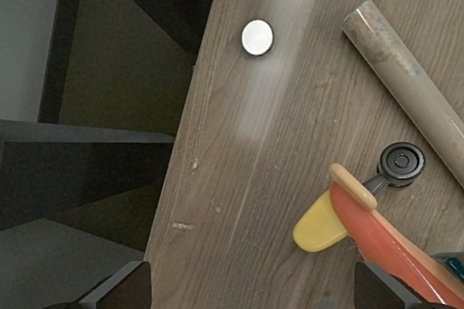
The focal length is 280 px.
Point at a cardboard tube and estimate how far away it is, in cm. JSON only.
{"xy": [418, 109], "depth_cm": 31.4}
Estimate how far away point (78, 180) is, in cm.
57.2
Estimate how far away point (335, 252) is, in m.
0.380
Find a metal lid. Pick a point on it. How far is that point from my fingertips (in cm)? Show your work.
Where the fingertips would meet: at (252, 279), depth: about 12.5 cm
Metal lid: at (259, 33), depth: about 33.3 cm
Forward = object depth - fingertip depth = 33.3 - 12.5 = 20.8 cm
Right of the fingertips: about 0.4 cm
Down from the fingertips: about -22.1 cm
Distance = sqrt(forward^2 + right^2 + down^2) = sqrt(20.8^2 + 0.4^2 + (-22.1)^2) = 30.4 cm
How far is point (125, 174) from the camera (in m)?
0.751
